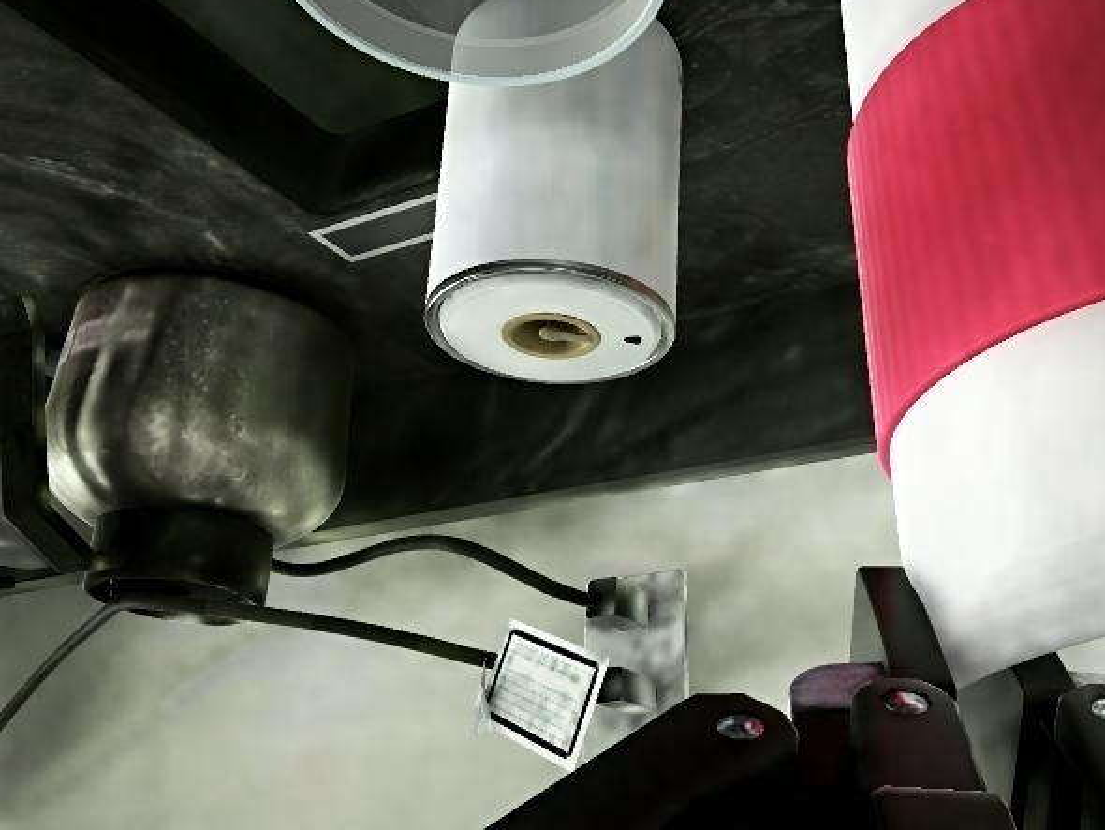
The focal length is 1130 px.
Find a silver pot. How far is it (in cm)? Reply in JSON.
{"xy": [212, 411], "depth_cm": 59.6}
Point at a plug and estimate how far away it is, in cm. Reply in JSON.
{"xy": [620, 606], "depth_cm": 60.7}
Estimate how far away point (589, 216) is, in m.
0.393
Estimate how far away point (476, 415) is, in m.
0.733
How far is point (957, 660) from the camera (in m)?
0.138
